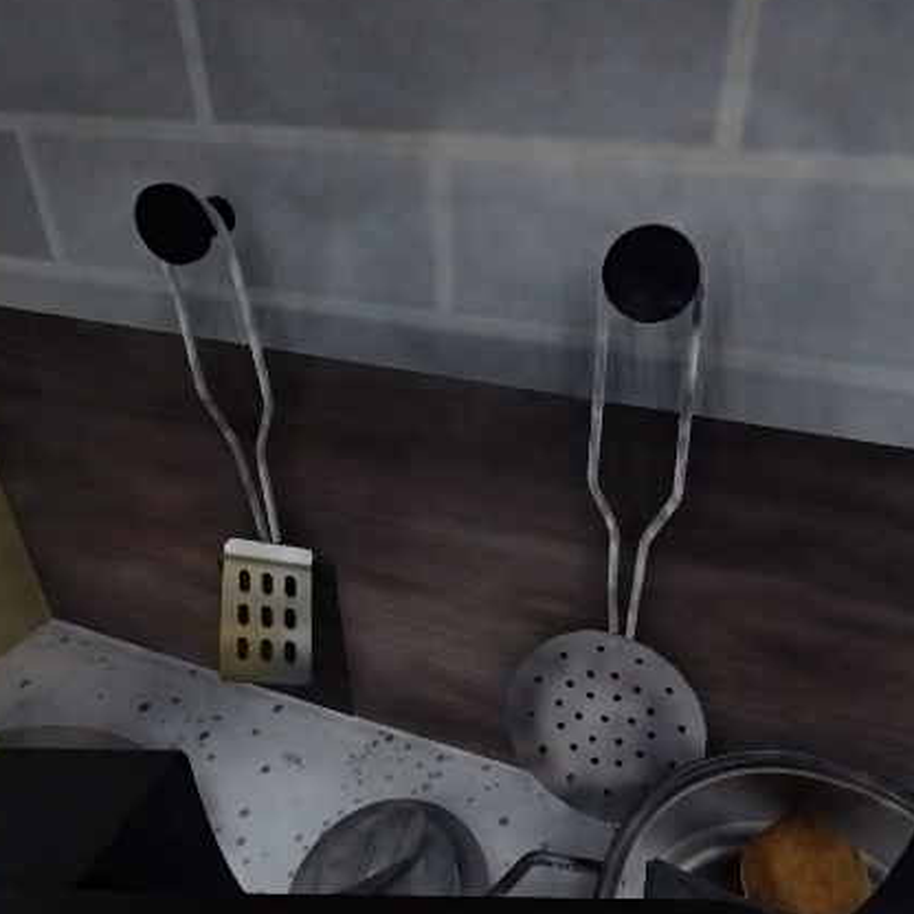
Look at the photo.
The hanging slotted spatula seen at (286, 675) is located 10 centimeters from the end effector's fingertips.
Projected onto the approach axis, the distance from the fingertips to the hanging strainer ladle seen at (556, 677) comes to 5 centimeters.
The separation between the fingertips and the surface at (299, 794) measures 10 centimeters.
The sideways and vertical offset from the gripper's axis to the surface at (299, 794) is 7 centimeters left and 4 centimeters down.
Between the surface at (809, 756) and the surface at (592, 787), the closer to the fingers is the surface at (592, 787).
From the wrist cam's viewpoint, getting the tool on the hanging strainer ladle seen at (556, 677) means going up.
